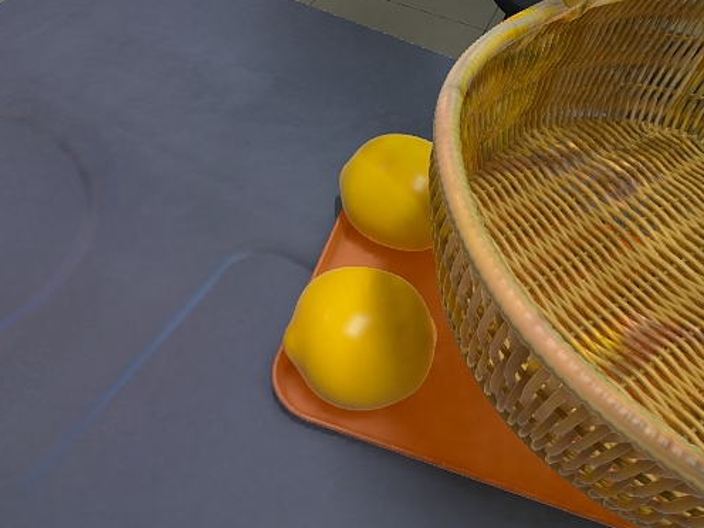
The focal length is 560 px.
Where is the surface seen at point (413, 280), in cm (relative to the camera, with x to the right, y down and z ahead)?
(4.3, 1.1, 38.4)

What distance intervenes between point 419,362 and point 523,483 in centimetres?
9.6

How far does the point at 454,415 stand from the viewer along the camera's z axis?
32.9cm

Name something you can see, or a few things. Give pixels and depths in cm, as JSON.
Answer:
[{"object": "wicker basket", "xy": [551, 44], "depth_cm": 24.7}, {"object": "yellow citrus fruit", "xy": [385, 334], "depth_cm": 27.3}]

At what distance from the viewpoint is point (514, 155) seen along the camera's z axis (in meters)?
0.283

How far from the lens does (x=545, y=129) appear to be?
0.296 meters

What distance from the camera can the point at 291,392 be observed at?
0.328 m

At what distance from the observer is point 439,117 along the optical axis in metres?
0.177

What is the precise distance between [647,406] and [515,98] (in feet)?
0.475

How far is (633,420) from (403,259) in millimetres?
276

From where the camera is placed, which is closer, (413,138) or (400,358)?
(400,358)

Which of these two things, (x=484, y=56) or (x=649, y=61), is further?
(x=649, y=61)

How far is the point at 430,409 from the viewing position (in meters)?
0.330

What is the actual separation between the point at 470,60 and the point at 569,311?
0.355 feet

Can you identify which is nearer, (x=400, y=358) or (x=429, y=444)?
(x=400, y=358)

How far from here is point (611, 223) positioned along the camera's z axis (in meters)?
0.260

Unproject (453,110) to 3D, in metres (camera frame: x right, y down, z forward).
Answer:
(0.032, -0.049, 0.178)

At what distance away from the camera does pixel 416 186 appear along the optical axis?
0.341 metres
